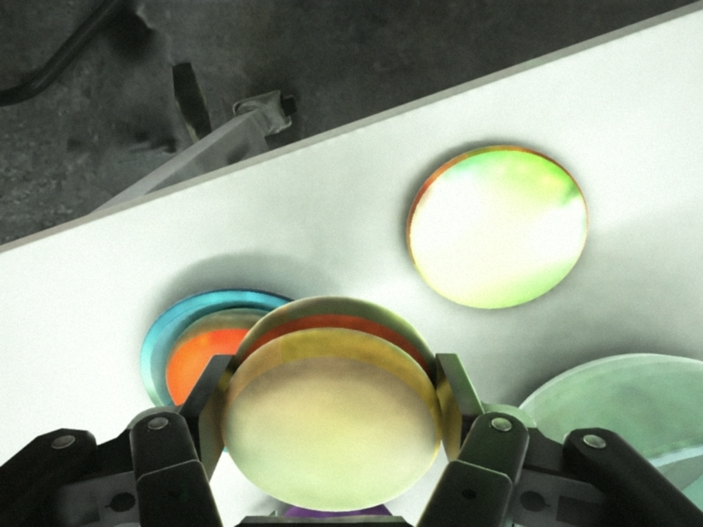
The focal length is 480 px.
direct distance the pale round disc at pixel (x=456, y=243)–the spot at pixel (x=459, y=291) = 2.3 cm
direct distance the spot at pixel (x=355, y=267)–the spot at pixel (x=53, y=403) = 17.3 cm
direct distance the spot at pixel (x=462, y=378)–the spot at pixel (x=153, y=513) = 8.5 cm
direct distance the spot at pixel (x=499, y=350)–the spot at pixel (x=421, y=232) = 7.7 cm
